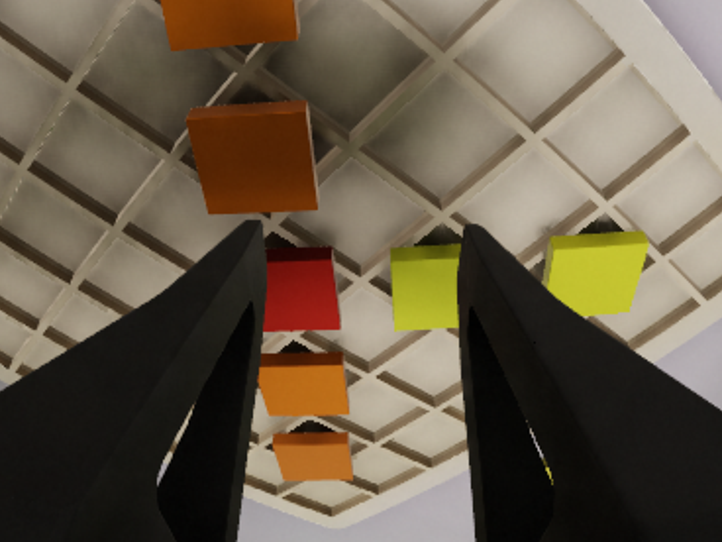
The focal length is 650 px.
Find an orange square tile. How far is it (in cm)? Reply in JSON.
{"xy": [238, 179], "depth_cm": 14.3}
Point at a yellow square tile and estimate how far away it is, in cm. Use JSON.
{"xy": [591, 266], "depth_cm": 15.8}
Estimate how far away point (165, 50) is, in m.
0.135
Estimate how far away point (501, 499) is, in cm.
8.9
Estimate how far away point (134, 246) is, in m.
0.162
